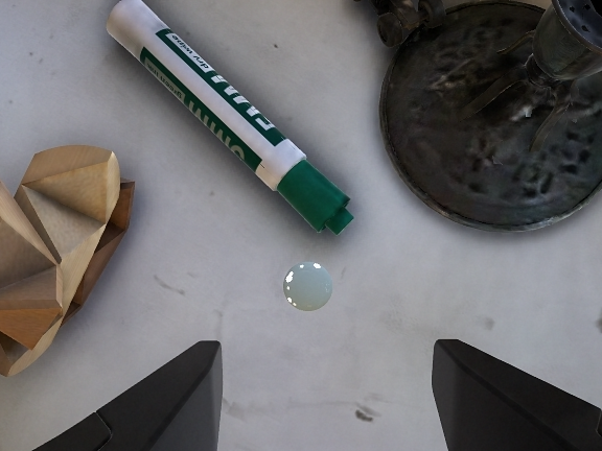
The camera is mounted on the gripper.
Please estimate how far the translucent glass bead located at [314, 285] lies from the metal candle holder located at [455, 120]. I need it in mm. Format: JSON -> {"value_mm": 79}
Estimate how far from the lens the spot at [38, 54] is. I need it in mm. Format: JSON -> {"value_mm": 231}
Quick check: how far is the spot at [62, 152] from the small dark toy vehicle located at [426, 12] in mm? Format: JSON -> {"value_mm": 145}
Measure how far the spot at [25, 405] and the spot at [55, 206] are from each other. I need it in mm. Format: JSON -> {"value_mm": 79}
What distance separates the metal candle holder located at [455, 120] from the camera in mm? Format: JSON -> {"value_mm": 216}
Range to the spot at [62, 152] in mm? Format: JSON -> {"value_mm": 178}
In the actual world, the spot at [328, 208] is how far from the spot at [38, 54] in mm? Format: JSON -> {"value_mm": 135}
